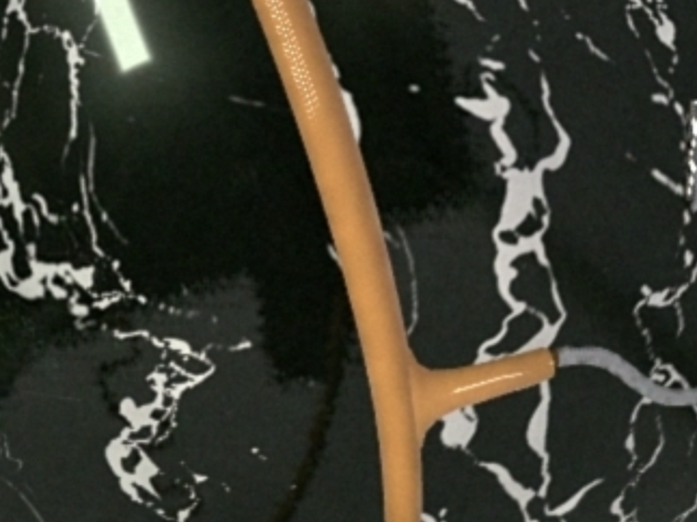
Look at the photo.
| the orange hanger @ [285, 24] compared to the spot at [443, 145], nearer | the orange hanger @ [285, 24] |
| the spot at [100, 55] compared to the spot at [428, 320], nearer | the spot at [100, 55] |
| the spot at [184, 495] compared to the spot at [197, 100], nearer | the spot at [197, 100] |
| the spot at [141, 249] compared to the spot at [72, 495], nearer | the spot at [141, 249] |
